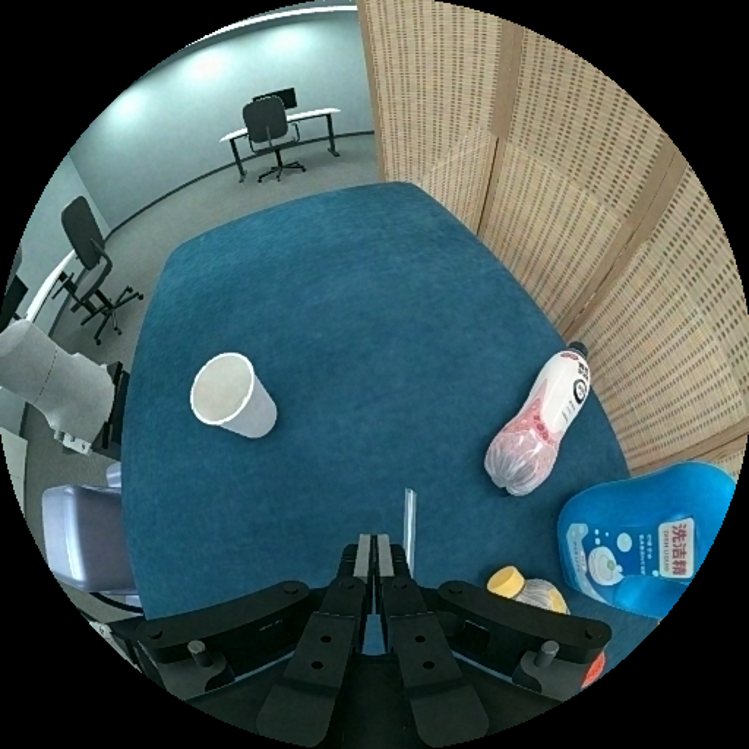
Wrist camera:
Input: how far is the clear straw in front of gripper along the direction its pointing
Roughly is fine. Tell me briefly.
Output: About 12 centimeters.
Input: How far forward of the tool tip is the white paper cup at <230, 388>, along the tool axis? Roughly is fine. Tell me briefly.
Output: About 15 centimeters, forward only.
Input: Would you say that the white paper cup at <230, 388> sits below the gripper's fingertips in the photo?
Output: No.
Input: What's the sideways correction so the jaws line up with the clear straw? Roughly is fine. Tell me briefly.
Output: Around 3 centimeters to the right.
